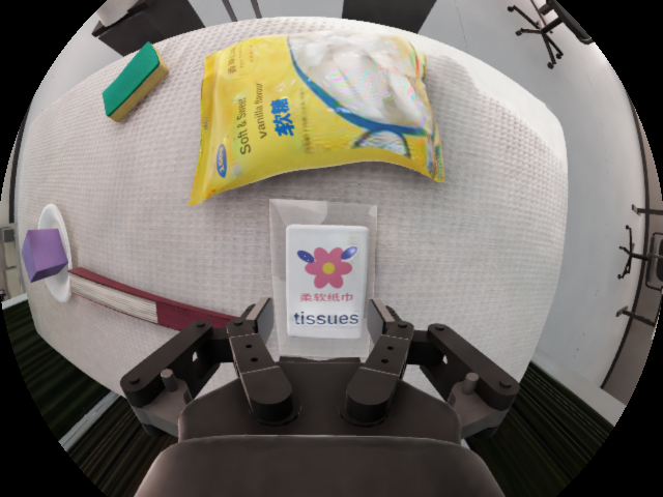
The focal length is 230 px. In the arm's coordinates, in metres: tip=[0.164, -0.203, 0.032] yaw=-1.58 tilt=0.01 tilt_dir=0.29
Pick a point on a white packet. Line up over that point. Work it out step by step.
White packet: pixel (322, 280)
Where the gripper would land: (320, 290)
Offset right in the picture ~ 0.002 m
Offset up in the picture ~ 0.009 m
Picture right, in the arm's axes = (cos(yaw), sin(yaw)) = (cos(-1.58), sin(-1.58)) = (-0.009, -1.000)
Picture up, in the arm's axes = (-sin(yaw), cos(yaw)) = (1.000, -0.009)
Move = offset right * picture right + offset up * picture up = 0.002 * (-0.009, -1.000) + 0.009 * (1.000, -0.009) = (0.009, -0.002) m
Target = tip + move = (0.164, -0.203) + (0.009, -0.002) = (0.173, -0.205) m
Length of the move = sqrt(0.009**2 + (-0.002)**2) = 0.009 m
Lined up to begin with (within 0.02 m)? 0.009 < 0.02, so yes
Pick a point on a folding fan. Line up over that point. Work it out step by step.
Folding fan: pixel (139, 300)
Where the gripper would land: (320, 290)
Offset right in the picture ~ -0.213 m
Offset up in the picture ~ -0.031 m
Picture right, in the arm's axes = (cos(yaw), sin(yaw)) = (cos(-1.58), sin(-1.58)) = (-0.009, -1.000)
Picture up, in the arm's axes = (-sin(yaw), cos(yaw)) = (1.000, -0.009)
Move = offset right * picture right + offset up * picture up = -0.213 * (-0.009, -1.000) + (-0.031) * (1.000, -0.009) = (-0.029, 0.213) m
Target = tip + move = (0.164, -0.203) + (-0.029, 0.213) = (0.135, 0.010) m
Length of the move = sqrt((-0.029)**2 + 0.213**2) = 0.215 m
Lined up to begin with (within 0.02 m)? 0.215 >= 0.02, so no
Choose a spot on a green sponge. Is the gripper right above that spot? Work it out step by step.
Green sponge: pixel (142, 75)
Where the gripper would land: (320, 290)
Offset right in the picture ~ -0.219 m
Offset up in the picture ~ 0.237 m
Picture right, in the arm's axes = (cos(yaw), sin(yaw)) = (cos(-1.58), sin(-1.58)) = (-0.009, -1.000)
Picture up, in the arm's axes = (-sin(yaw), cos(yaw)) = (1.000, -0.009)
Move = offset right * picture right + offset up * picture up = -0.219 * (-0.009, -1.000) + 0.237 * (1.000, -0.009) = (0.239, 0.217) m
Target = tip + move = (0.164, -0.203) + (0.239, 0.217) = (0.403, 0.014) m
Length of the move = sqrt(0.239**2 + 0.217**2) = 0.323 m
Lined up (within 0.02 m)? 0.323 >= 0.02, so no
